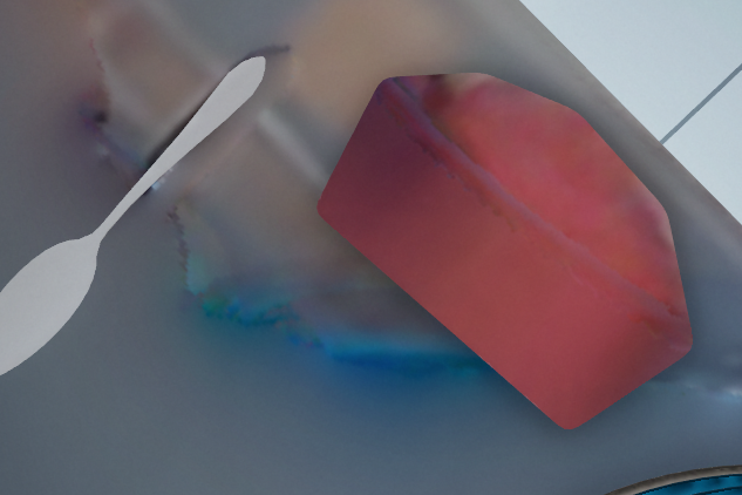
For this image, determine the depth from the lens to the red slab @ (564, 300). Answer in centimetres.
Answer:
26.2 cm
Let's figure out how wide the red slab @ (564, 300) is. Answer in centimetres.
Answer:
8.2 cm
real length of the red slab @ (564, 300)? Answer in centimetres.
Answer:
13.5 cm
